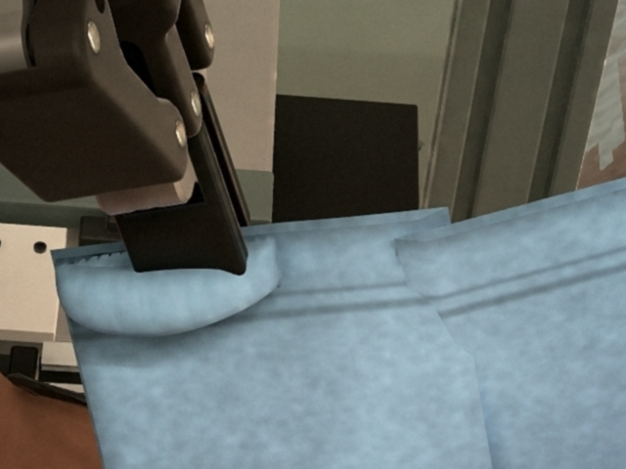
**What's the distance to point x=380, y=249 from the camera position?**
About 50.6 cm from the camera.

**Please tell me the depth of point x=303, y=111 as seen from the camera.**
Roughly 216.3 cm from the viewpoint.

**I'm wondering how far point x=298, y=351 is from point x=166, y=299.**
About 3.6 cm.

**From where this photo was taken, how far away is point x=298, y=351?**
Approximately 51.7 cm.

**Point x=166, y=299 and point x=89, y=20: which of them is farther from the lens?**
The more distant is point x=166, y=299.

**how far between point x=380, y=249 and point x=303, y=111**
Roughly 166.1 cm in a straight line.

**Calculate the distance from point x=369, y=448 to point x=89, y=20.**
About 14.8 cm.

